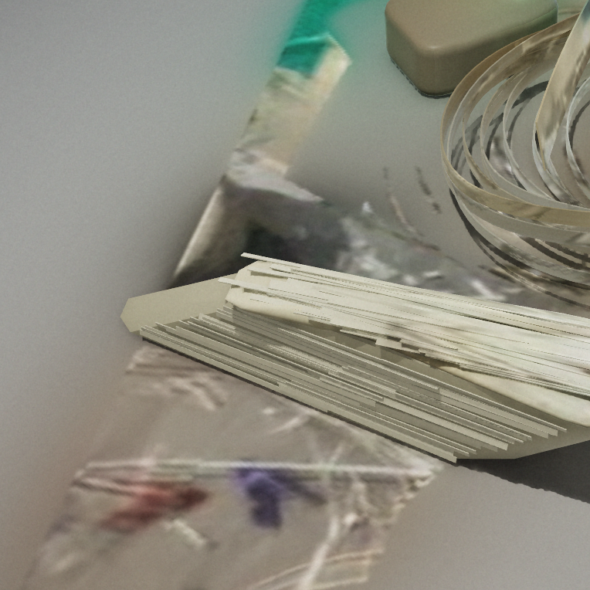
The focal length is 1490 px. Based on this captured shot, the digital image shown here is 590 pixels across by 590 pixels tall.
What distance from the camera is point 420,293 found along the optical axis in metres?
1.096

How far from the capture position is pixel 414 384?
1072 millimetres

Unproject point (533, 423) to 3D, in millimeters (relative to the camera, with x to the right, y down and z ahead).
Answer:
(165, 89, 1024)

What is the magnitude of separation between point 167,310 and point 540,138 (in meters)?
0.328

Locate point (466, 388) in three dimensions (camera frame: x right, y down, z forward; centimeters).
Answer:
(12.1, 6.6, 104.7)

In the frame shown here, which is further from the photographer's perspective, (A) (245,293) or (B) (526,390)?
(A) (245,293)

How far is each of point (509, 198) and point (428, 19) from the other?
0.932 ft

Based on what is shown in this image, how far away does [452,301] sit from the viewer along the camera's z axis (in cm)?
108.4

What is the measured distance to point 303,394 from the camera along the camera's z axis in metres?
1.150

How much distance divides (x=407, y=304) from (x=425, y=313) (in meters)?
0.017

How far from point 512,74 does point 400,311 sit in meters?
0.431

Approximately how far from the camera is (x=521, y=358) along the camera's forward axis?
1.031 m

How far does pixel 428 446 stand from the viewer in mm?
1099

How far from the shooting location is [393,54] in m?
1.504

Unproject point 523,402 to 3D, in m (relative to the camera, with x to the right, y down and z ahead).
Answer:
(0.157, 0.074, 1.017)

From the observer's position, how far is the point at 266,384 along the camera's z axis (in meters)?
1.169

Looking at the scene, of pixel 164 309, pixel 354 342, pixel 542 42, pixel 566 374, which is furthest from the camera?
pixel 542 42

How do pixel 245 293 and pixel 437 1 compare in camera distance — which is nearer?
pixel 245 293

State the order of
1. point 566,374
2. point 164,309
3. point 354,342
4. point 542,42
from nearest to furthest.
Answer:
point 566,374, point 354,342, point 164,309, point 542,42

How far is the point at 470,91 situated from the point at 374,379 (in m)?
0.384

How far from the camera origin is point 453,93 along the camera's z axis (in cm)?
135.4

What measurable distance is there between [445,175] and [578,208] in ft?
0.483

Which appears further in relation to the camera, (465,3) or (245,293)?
(465,3)
